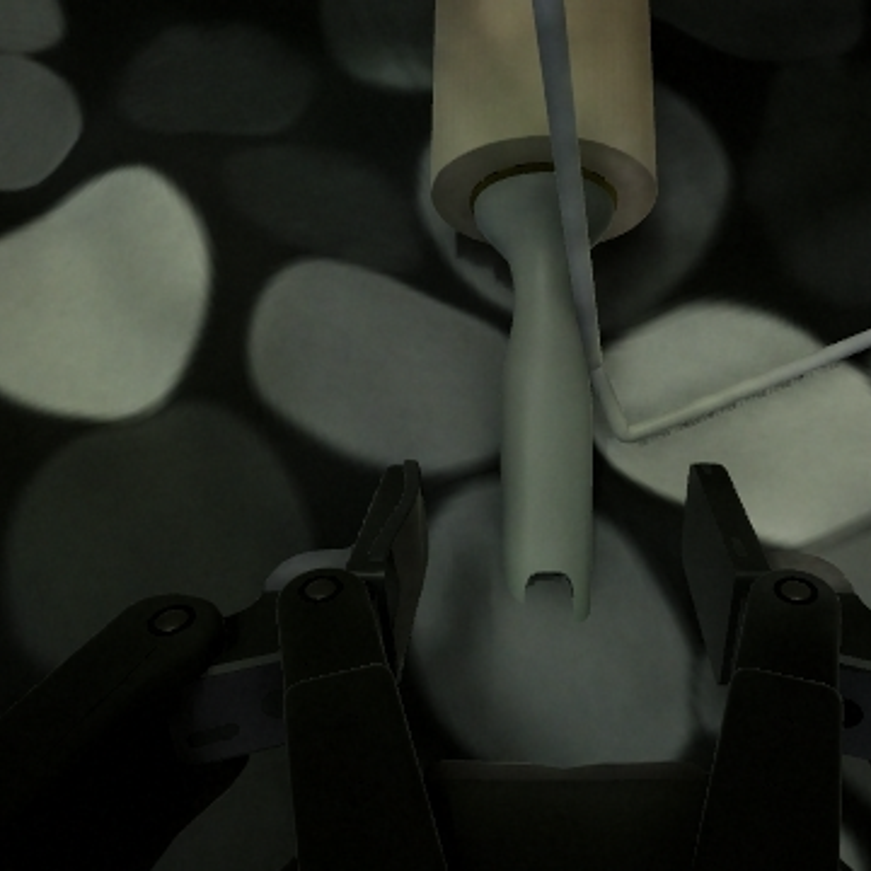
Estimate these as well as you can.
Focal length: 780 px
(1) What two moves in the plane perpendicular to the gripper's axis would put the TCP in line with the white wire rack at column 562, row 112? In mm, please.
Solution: right by 2 millimetres; up by 69 millimetres
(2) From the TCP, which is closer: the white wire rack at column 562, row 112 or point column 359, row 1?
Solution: the white wire rack
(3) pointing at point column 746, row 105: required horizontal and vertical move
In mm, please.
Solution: right by 64 millimetres; up by 66 millimetres
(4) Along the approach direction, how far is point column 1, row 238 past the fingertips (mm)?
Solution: roughly 108 millimetres
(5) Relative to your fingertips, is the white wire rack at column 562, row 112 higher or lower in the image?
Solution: higher
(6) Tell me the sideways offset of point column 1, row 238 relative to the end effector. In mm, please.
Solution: left by 167 millimetres
